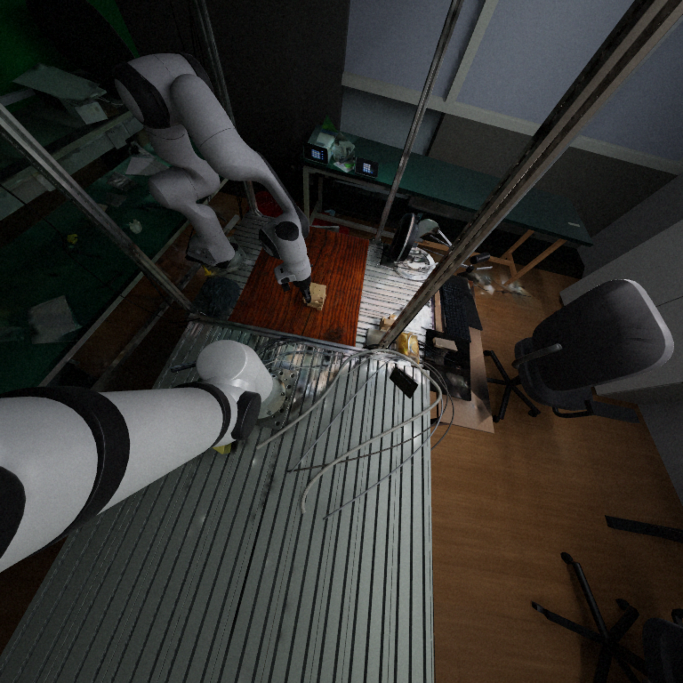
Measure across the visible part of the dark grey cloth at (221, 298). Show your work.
Physical span ~ 17.8 cm
Opposite edges: (200, 288), (234, 305)
Span in the image = sqrt((234 - 200)**2 + (305 - 288)**2) = 38 px
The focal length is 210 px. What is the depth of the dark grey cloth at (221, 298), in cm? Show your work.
Depth = focal length * physical span / span in the image = 210 * 17.8 / 38 = 98.4 cm
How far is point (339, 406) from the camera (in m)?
0.810
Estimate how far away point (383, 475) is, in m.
0.732
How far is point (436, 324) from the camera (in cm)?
114.7
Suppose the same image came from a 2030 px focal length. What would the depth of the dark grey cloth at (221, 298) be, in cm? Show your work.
Depth = focal length * physical span / span in the image = 2030 * 17.8 / 38 = 950.9 cm
